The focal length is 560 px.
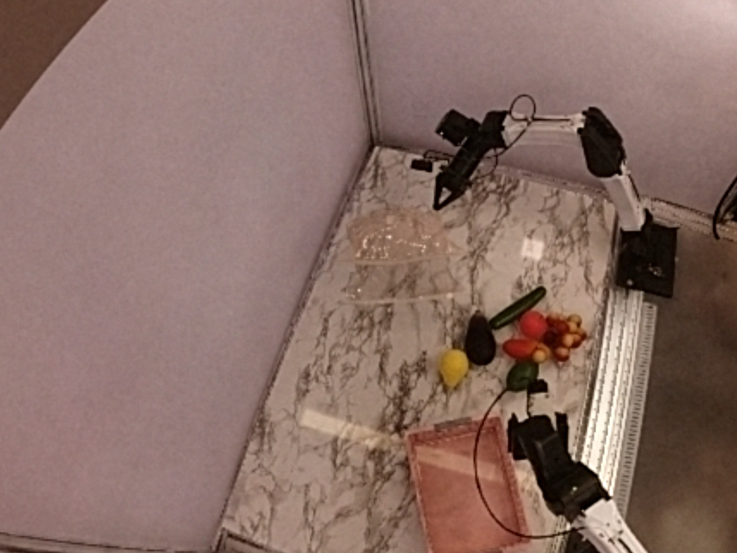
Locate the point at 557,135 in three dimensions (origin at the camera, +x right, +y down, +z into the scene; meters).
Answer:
(0.382, -0.294, 1.078)

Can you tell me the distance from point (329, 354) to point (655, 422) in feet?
2.58

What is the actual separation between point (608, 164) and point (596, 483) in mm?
640

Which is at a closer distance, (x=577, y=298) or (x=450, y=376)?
(x=450, y=376)

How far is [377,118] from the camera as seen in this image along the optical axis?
1549 mm

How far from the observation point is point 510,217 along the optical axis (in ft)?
4.71

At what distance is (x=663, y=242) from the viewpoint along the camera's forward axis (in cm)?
133.5

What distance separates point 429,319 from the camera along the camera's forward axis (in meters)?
1.33

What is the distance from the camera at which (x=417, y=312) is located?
1340 mm

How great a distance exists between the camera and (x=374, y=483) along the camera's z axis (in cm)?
116.2

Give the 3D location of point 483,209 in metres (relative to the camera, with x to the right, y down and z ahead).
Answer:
(0.303, -0.180, 1.459)

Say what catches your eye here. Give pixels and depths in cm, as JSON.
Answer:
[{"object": "dark purple eggplant", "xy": [486, 345], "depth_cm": 120.7}, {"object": "clear plastic container", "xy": [390, 247], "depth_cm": 112.9}, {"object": "green cucumber", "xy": [508, 316], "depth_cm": 127.2}]

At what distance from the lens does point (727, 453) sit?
1076 millimetres

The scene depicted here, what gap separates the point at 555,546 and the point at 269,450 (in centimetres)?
67.4

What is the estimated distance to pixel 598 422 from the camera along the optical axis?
116.0 centimetres

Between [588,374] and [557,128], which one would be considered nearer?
[557,128]

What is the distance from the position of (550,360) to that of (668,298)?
14.65 inches
